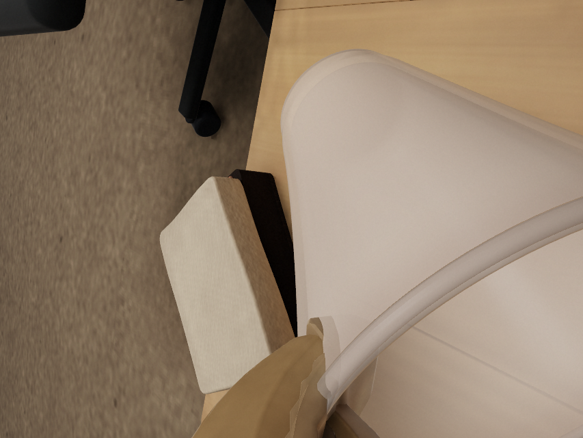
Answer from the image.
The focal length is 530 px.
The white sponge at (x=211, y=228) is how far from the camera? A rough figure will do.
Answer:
30 cm
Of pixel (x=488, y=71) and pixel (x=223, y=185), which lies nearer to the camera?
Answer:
Pixel (x=488, y=71)
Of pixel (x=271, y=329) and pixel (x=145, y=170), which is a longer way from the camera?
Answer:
Pixel (x=145, y=170)
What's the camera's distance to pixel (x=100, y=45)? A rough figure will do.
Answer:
171 cm
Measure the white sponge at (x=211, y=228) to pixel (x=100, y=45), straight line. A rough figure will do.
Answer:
162 cm
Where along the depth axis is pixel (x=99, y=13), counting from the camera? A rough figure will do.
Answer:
172 cm
